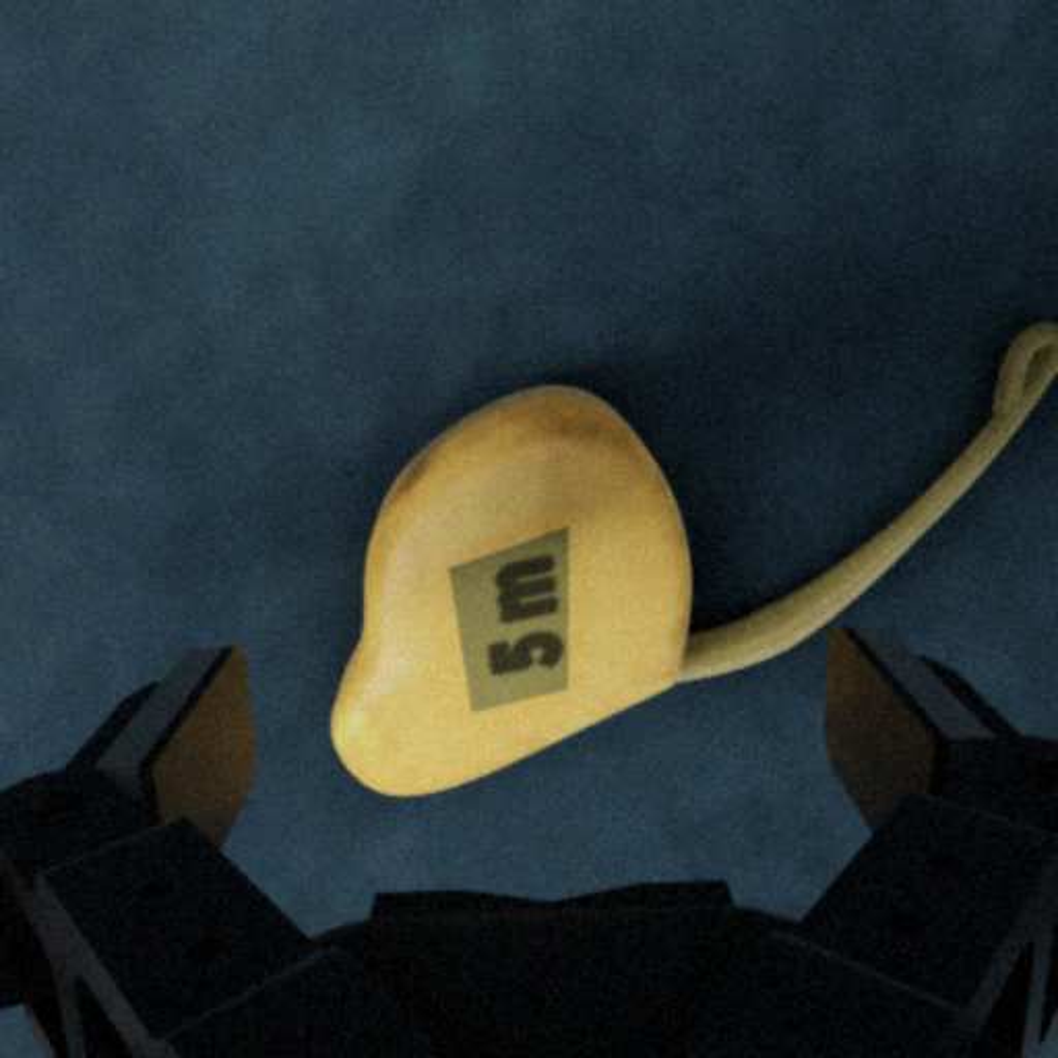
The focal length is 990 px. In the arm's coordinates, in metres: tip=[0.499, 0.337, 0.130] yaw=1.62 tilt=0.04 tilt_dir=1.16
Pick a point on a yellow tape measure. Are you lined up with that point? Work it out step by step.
Yellow tape measure: at (511, 637)
Going straight down, the gripper lands at: (523, 570)
Error right in the picture ≈ -0.003 m
Error up in the picture ≈ -0.015 m
Picture right, in the arm's axes = (cos(yaw), sin(yaw)) = (cos(1.62), sin(1.62)) = (-0.049, 0.999)
Picture up, in the arm's axes = (-sin(yaw), cos(yaw)) = (-0.999, -0.049)
Move = error right · picture right + error up · picture up = -0.003 · (-0.049, 0.999) + (-0.015) · (-0.999, -0.049) = (0.015, -0.002) m
New position = tip + move = (0.499, 0.337) + (0.015, -0.002) = (0.514, 0.335) m
Length of the move = √(0.015² + (-0.002)²) = 0.015 m
Lined up (within 0.02 m)? 0.015 < 0.02, so yes
